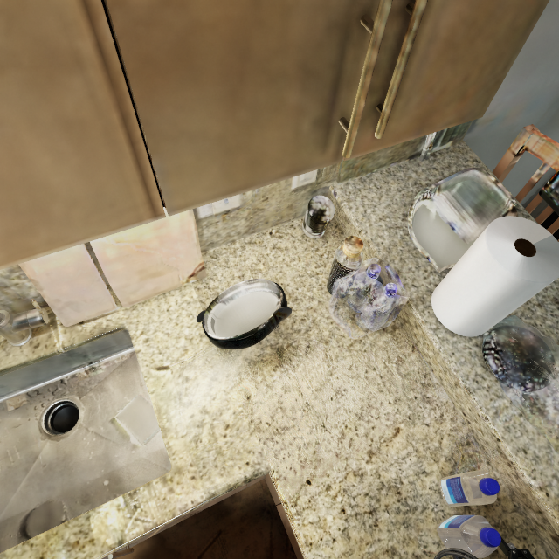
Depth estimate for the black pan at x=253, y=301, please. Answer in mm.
around 1105 mm
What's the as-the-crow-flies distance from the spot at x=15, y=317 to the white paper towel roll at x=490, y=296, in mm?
around 1057 mm
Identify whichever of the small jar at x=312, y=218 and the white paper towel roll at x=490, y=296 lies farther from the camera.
the small jar
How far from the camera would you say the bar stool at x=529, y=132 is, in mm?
around 1251 mm
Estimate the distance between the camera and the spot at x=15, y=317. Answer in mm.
around 1008 mm
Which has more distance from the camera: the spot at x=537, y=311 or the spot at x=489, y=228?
the spot at x=537, y=311
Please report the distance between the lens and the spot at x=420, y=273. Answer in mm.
around 1099 mm
